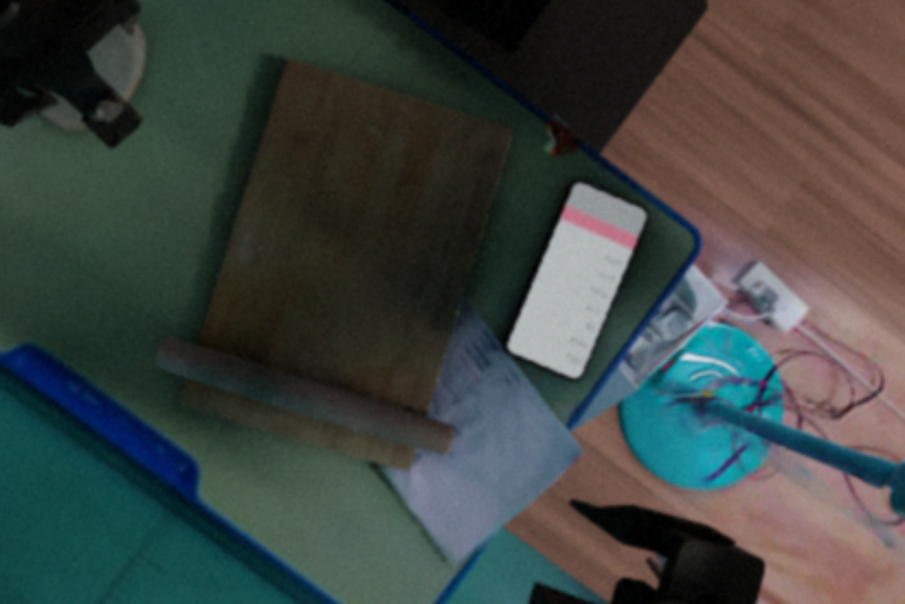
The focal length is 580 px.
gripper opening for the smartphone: 76 millimeters
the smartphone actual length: 162 millimeters
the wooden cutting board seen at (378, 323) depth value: 484 millimeters
